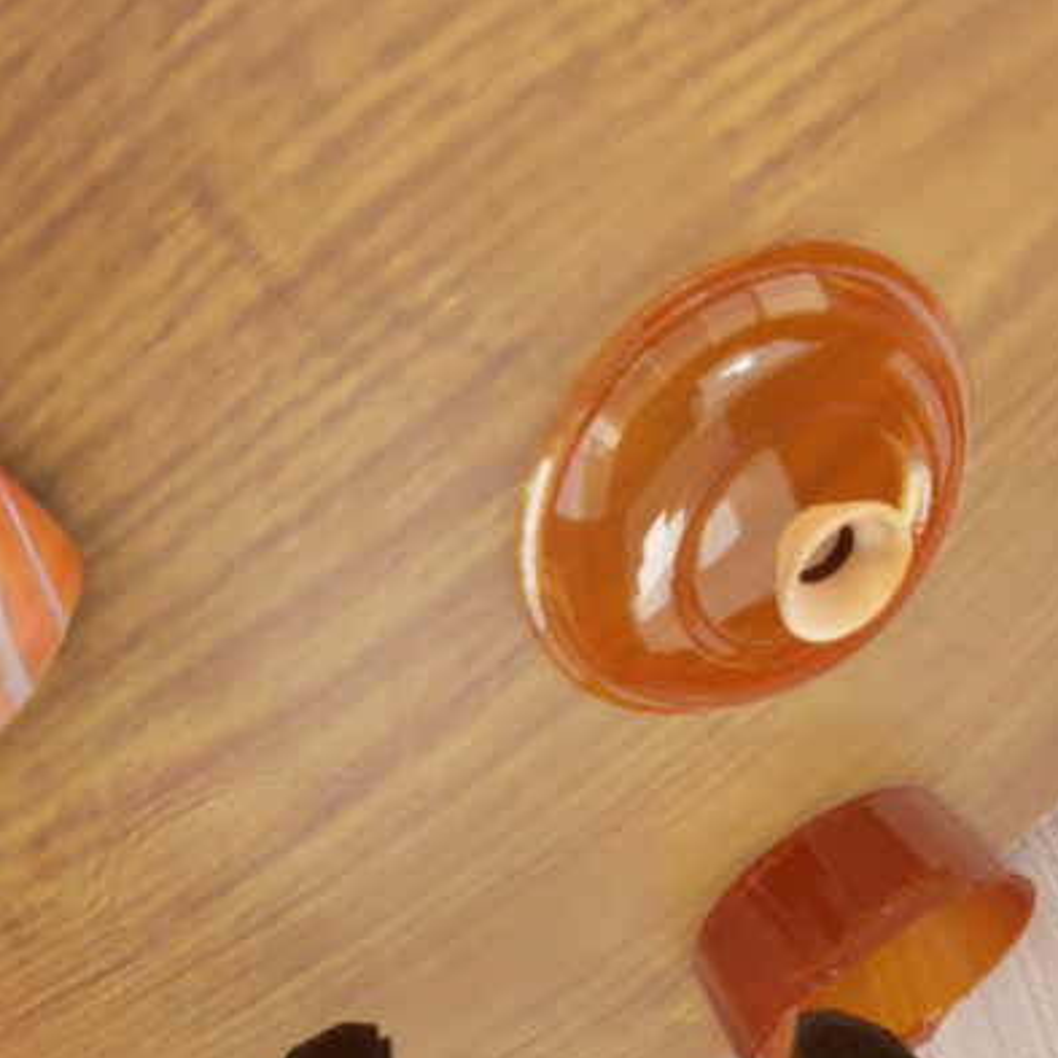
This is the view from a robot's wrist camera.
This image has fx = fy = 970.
The orange transparent lid near column 650, row 580 sits 13.6cm from the camera.
In camera coordinates, the reddish-brown pot near column 892, row 857 has a depth of 18.8cm.
The true width of the orange transparent lid near column 650, row 580 is 8.5cm.
